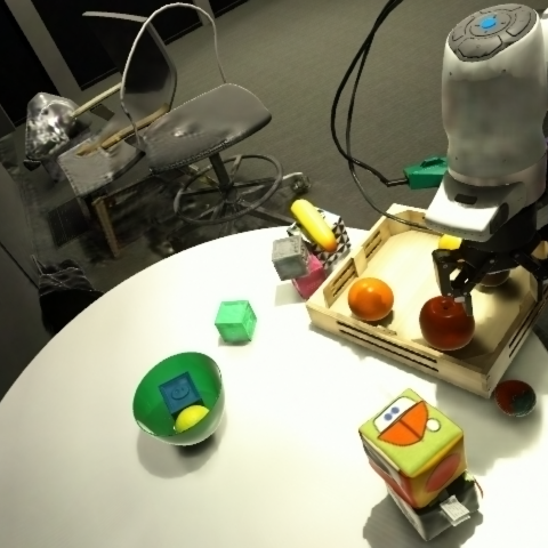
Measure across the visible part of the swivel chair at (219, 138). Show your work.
Real size ~ 56.1 cm
Edge pixels: (208, 91), (239, 217)
Size in pixels = sqrt((239 - 208)**2 + (217 - 91)**2) = 130 px
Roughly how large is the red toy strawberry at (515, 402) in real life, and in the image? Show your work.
Real size ~ 4.5 cm
Edge pixels: (515, 380), (515, 416)
Size in pixels = 416 - 380 = 36 px
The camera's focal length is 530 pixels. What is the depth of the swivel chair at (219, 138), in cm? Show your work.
Depth = focal length * real size / size in pixels = 530 * 56.1 / 130 = 228.7 cm
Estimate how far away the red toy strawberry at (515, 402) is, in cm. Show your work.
Depth = focal length * real size / size in pixels = 530 * 4.5 / 36 = 66.2 cm
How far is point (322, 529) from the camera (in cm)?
67.2
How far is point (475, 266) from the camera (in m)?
0.62
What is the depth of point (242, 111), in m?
2.00
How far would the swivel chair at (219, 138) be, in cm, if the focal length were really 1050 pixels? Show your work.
Depth = focal length * real size / size in pixels = 1050 * 56.1 / 130 = 453.1 cm
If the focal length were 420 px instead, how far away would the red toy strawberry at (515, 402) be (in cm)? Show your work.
Depth = focal length * real size / size in pixels = 420 * 4.5 / 36 = 52.5 cm
